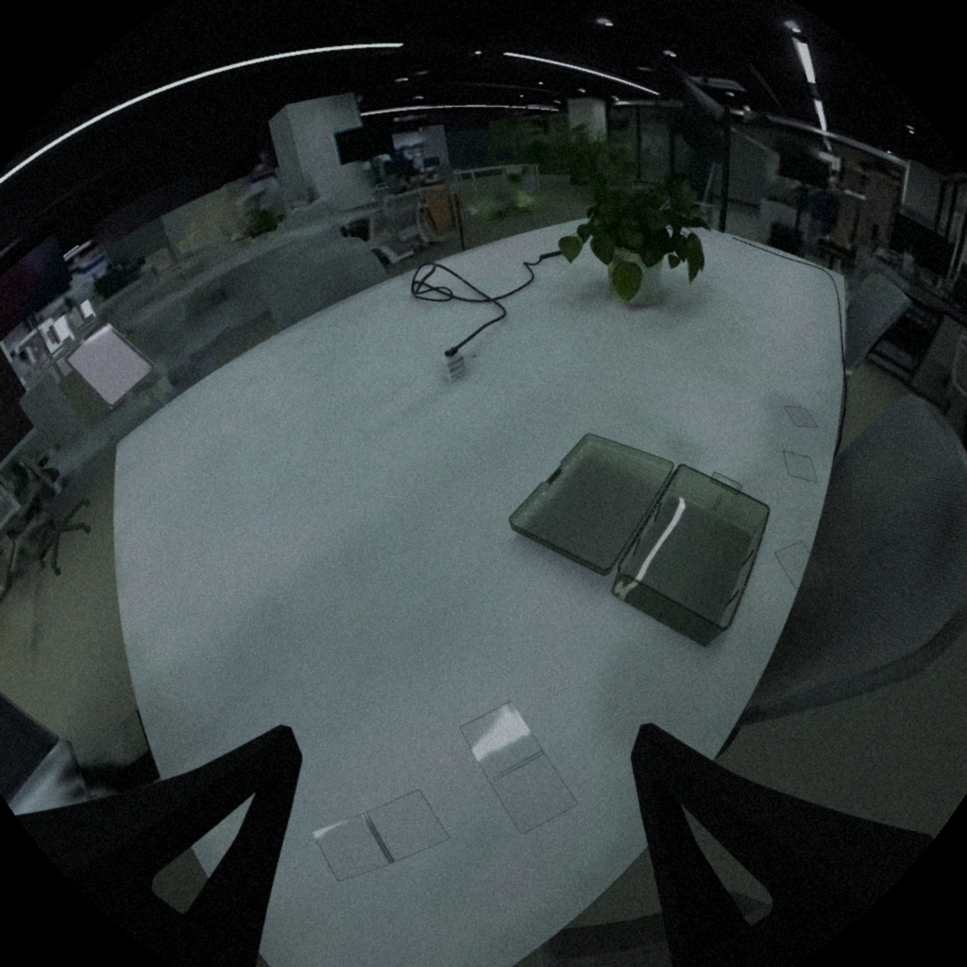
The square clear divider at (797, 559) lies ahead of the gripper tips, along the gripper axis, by 25.0 centimeters.
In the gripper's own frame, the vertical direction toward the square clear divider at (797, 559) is down.
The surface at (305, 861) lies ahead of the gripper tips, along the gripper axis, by 6.6 centimeters.
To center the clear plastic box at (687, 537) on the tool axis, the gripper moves 22.6 centimeters right and 5.3 centimeters down.
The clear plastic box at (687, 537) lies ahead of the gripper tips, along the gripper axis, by 29.9 centimeters.
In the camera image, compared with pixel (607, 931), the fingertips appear higher.
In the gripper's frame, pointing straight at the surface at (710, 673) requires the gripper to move down.
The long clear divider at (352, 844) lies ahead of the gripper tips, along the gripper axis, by 8.4 centimeters.
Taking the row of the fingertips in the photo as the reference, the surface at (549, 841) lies below it.
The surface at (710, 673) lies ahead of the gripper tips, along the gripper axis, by 18.0 centimeters.
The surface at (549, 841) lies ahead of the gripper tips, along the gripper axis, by 8.7 centimeters.
